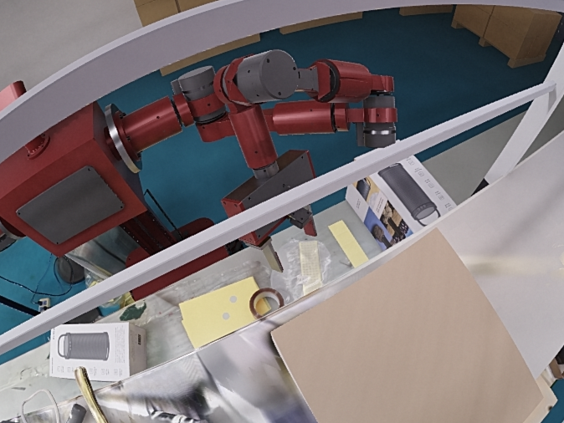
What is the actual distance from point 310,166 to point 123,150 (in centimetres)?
38.6

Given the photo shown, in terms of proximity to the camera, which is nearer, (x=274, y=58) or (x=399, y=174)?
(x=274, y=58)

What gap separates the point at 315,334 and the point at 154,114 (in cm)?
55.1

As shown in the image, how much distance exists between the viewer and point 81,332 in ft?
2.640

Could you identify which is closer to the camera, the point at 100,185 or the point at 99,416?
the point at 99,416

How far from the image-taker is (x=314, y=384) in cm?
27.6

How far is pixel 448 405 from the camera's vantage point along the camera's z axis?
244 mm

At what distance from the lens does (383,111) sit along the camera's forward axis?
1.744 feet

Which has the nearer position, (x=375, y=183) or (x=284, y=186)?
(x=284, y=186)

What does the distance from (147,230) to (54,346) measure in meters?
0.610

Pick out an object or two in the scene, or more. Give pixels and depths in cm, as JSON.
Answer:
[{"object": "speaker box", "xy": [375, 225], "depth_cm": 100.1}]

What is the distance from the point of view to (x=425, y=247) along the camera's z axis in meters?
0.344

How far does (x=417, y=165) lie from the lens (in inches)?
35.69

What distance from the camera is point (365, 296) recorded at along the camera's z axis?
0.321m

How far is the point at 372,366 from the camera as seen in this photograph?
28.0 cm

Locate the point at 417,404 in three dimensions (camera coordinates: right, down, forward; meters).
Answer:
(0.143, 0.201, 0.251)

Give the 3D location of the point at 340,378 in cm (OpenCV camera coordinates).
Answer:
(6.0, 17.2, 27.7)

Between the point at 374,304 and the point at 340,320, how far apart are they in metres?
0.043
